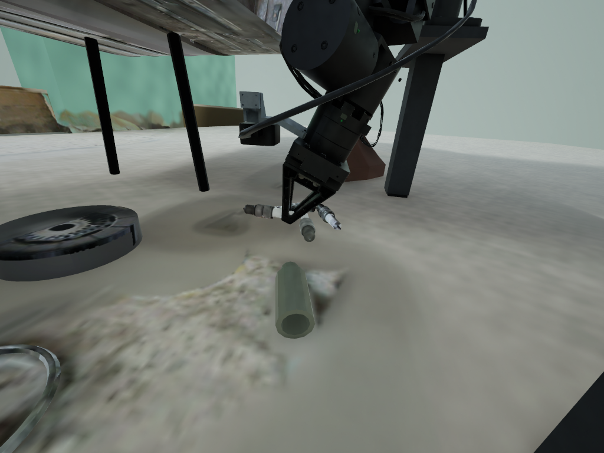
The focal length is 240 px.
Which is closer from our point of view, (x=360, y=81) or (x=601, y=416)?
(x=601, y=416)

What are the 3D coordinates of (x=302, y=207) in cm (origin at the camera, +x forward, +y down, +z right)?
(30.4, -2.4, 0.0)

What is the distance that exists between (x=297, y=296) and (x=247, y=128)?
138mm

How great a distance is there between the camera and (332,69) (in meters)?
0.178

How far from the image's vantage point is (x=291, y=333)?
0.161 m

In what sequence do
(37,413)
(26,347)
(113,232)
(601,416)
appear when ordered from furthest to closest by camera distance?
(113,232) → (26,347) → (37,413) → (601,416)

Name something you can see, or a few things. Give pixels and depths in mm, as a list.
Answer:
- spark plug (268, 212): 319 mm
- thin grey ring (51, 360): 133 mm
- small socket (291, 301): 159 mm

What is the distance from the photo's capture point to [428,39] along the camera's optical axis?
1.058 ft

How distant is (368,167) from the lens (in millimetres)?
591

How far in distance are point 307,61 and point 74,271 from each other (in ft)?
0.842

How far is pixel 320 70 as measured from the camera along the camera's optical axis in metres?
0.176

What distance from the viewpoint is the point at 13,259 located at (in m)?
0.188

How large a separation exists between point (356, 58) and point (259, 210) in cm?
20.0

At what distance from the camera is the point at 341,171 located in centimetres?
24.2

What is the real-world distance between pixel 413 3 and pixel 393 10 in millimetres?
37

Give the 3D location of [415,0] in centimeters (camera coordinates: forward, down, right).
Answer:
(20.1, -18.8, 9.4)

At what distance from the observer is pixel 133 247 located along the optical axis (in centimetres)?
25.0

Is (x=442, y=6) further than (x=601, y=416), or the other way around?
(x=442, y=6)
